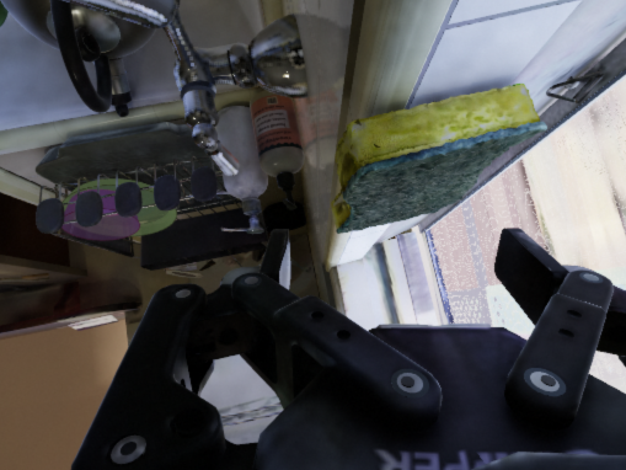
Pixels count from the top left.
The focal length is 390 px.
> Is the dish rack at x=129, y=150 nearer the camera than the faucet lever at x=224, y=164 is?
No.
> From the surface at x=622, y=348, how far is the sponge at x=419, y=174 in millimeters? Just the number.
88
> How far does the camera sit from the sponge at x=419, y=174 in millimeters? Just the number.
157
